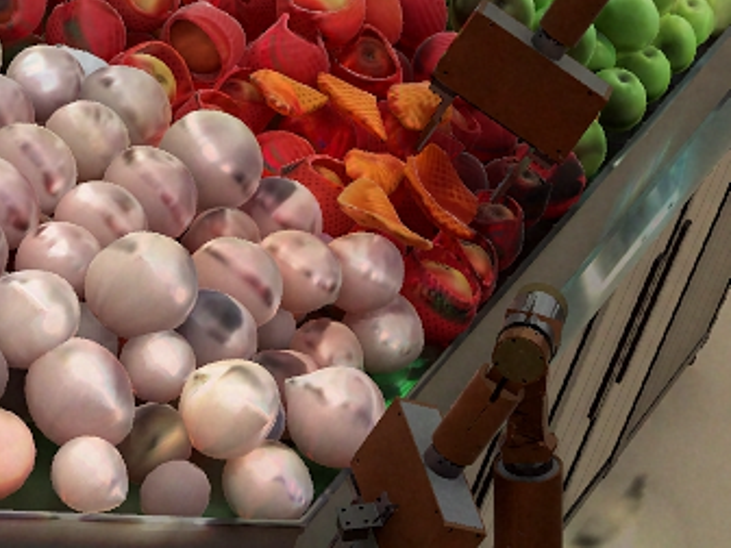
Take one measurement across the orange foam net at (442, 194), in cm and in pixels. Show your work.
Real size ≈ 10.1 cm
Opposite edges: (416, 156), (472, 239)
Apparent size = √((472 − 416)² + (239 − 156)²) = 100 px
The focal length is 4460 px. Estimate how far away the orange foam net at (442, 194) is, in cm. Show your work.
Depth = focal length × real size ÷ apparent size = 4460 × 10.1 ÷ 100 = 450.5 cm
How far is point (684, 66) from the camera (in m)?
5.00
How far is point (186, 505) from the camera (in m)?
3.96
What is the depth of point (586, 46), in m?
4.76
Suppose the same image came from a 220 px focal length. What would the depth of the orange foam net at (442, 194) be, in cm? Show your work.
Depth = focal length × real size ÷ apparent size = 220 × 10.1 ÷ 100 = 22.2 cm
